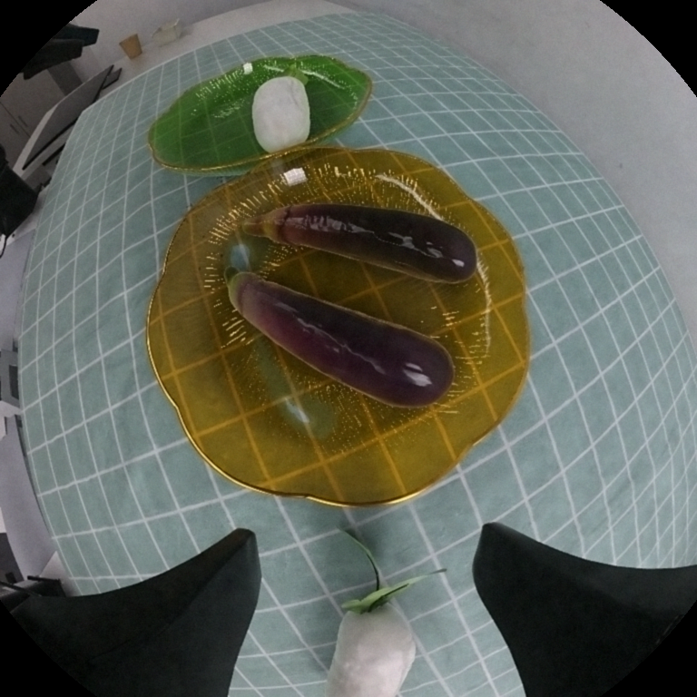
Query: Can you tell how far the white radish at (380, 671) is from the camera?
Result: Approx. 9.8 cm
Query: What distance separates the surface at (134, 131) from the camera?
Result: Approx. 27.6 cm
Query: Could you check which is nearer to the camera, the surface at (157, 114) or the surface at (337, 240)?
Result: The surface at (337, 240)
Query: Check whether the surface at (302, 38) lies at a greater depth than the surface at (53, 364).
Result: Yep
